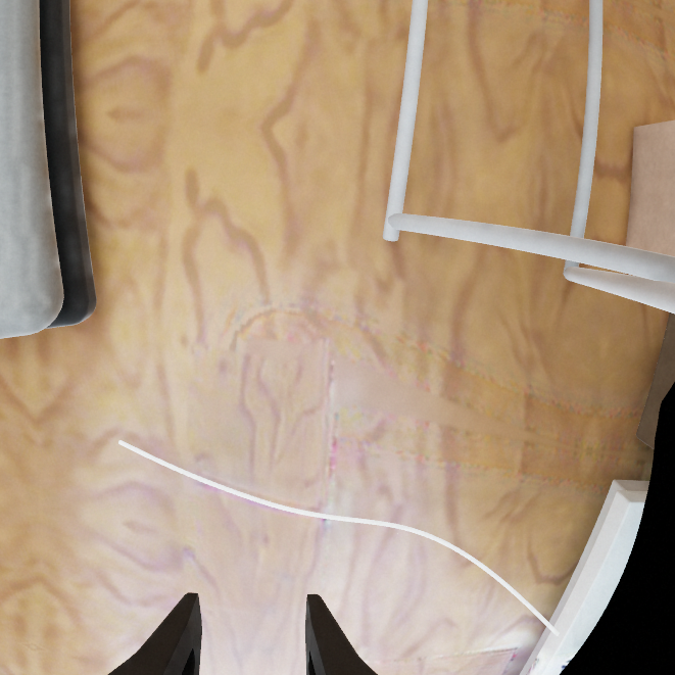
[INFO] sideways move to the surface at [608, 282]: 31 cm right
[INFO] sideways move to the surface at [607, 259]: 25 cm right
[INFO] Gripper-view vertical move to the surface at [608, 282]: up
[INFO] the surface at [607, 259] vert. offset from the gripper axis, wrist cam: 6 cm up
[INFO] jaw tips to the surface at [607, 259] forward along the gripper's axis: 24 cm
